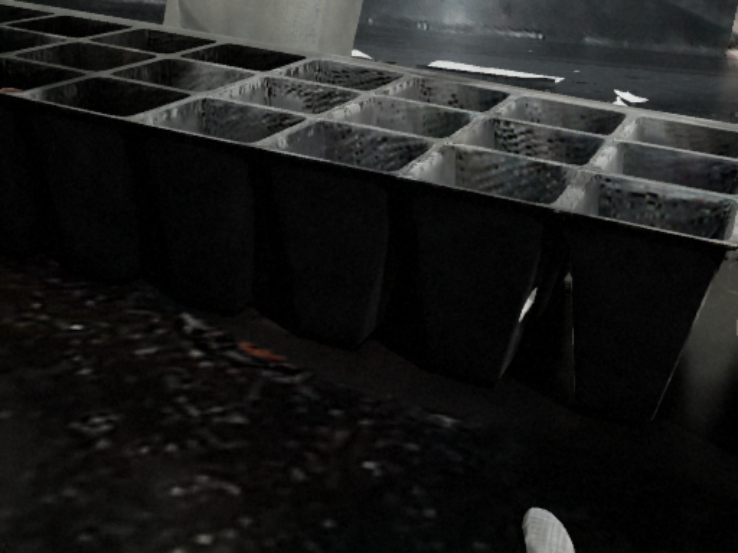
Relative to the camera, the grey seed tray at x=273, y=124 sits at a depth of 0.204 m.
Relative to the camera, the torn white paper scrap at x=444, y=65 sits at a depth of 0.440 m.
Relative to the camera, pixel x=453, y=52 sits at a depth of 0.494 m.
